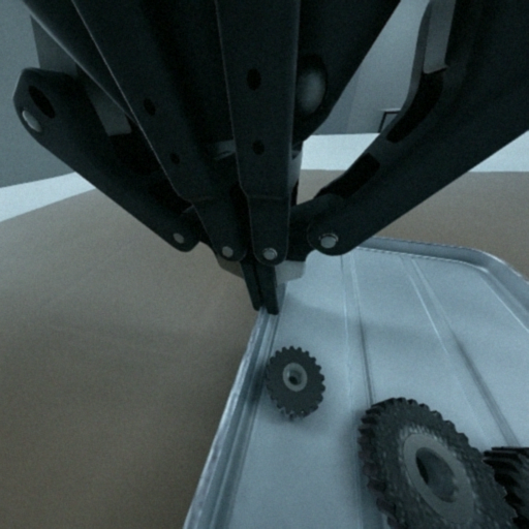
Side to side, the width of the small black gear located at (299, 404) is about 21mm.
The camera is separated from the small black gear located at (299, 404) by 56mm.
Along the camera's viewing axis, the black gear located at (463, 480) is 43mm out.
